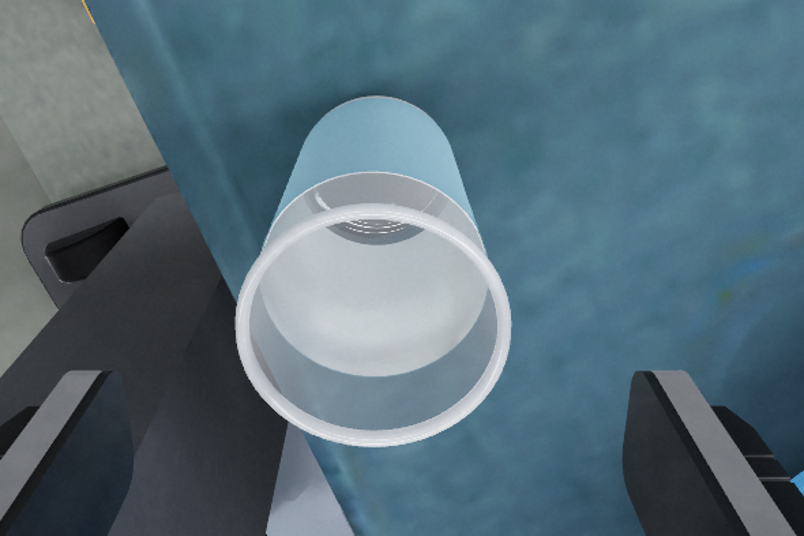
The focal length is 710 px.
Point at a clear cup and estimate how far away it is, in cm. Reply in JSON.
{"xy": [369, 359], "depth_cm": 17.3}
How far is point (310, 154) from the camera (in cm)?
18.5
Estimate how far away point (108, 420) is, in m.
0.105
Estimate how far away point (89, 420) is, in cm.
9.8
